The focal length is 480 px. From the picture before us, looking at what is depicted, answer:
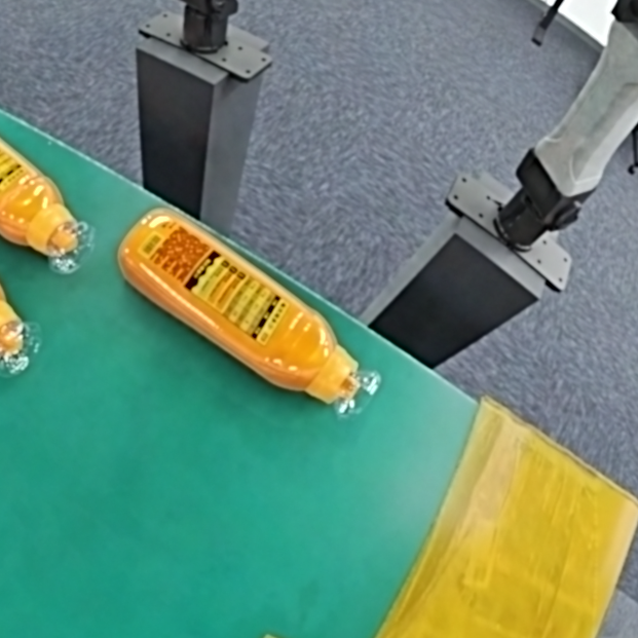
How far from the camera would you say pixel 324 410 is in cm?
51.2

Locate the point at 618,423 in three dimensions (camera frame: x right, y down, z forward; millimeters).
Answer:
(1173, 381, 1592)

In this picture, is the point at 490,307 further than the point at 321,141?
No

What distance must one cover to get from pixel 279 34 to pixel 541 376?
176.3 cm

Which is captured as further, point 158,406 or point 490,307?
point 490,307

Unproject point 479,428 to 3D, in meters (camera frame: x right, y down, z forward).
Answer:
(0.197, 0.129, 0.553)

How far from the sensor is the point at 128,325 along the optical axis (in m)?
0.486

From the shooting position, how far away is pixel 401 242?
158.7cm

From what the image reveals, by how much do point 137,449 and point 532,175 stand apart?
514 mm

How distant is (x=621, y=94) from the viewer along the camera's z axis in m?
0.330

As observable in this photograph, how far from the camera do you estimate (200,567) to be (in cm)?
41.4

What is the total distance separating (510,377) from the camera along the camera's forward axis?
151.0 centimetres

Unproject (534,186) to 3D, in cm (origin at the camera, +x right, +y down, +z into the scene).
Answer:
(24.6, -14.7, 49.4)

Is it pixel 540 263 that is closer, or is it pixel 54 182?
pixel 54 182

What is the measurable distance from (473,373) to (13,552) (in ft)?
4.459

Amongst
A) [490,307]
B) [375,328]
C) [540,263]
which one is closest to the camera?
[540,263]

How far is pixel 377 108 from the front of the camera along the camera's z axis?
1844 millimetres

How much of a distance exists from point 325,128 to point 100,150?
816 mm

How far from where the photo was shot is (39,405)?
1.396 feet

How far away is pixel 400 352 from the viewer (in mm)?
565

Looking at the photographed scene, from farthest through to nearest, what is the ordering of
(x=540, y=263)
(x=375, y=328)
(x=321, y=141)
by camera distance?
(x=321, y=141)
(x=375, y=328)
(x=540, y=263)

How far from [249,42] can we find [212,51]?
0.231ft

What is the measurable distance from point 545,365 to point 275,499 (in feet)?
4.585
